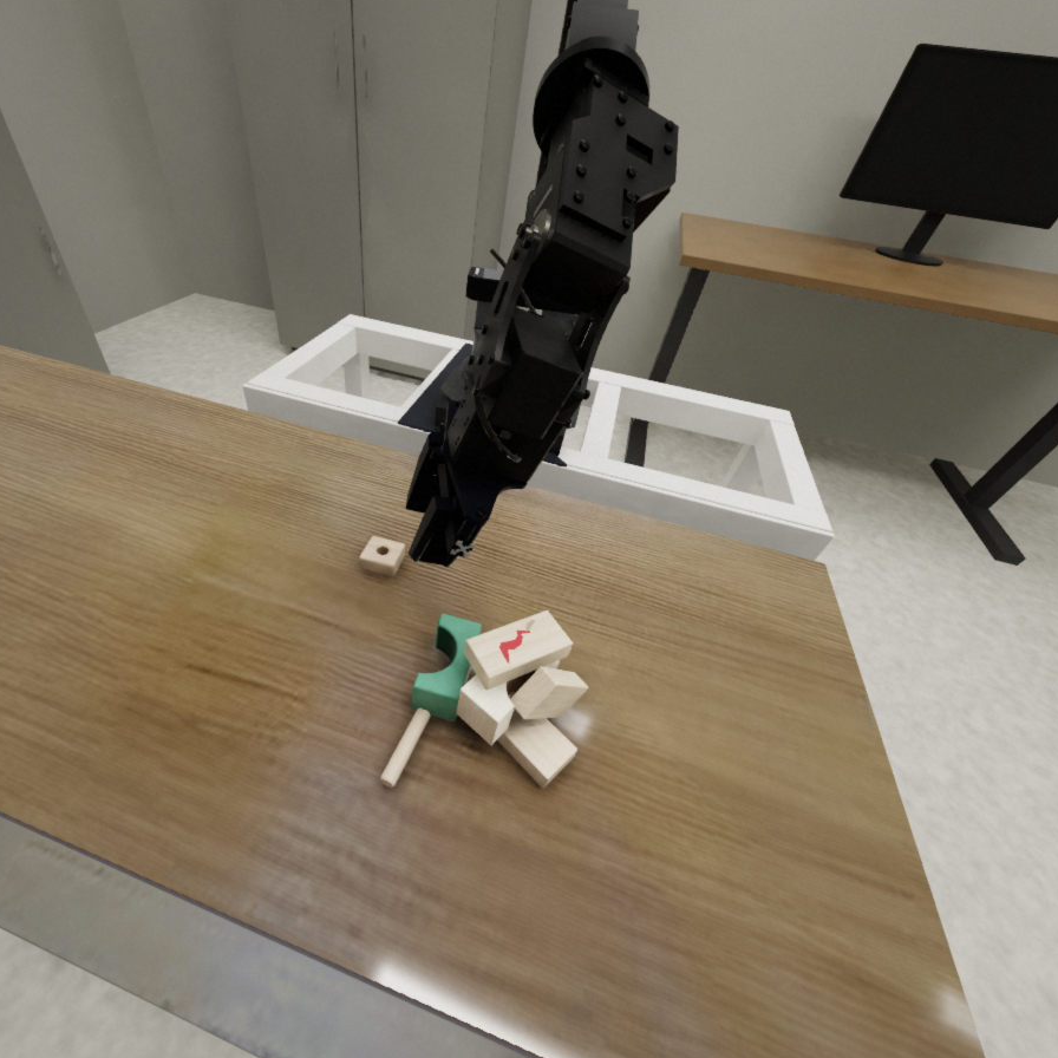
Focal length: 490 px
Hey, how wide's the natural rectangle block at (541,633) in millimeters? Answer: 30 mm
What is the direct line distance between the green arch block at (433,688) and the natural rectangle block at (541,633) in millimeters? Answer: 71 mm
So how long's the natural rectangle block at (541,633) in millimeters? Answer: 59 mm
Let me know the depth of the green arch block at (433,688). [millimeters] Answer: 289 mm
